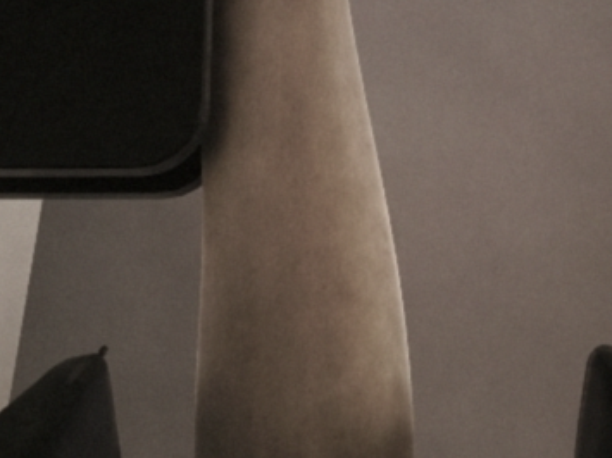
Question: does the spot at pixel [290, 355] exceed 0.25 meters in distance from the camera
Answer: No

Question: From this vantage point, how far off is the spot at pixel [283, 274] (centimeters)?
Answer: 12.1 centimeters

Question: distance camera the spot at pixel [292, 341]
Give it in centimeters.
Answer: 11.9 centimeters

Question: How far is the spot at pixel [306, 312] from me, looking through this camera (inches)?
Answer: 4.7 inches

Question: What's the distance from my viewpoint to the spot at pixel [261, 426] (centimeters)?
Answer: 11.8 centimeters

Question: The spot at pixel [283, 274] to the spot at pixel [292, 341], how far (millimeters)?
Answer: 9 millimeters

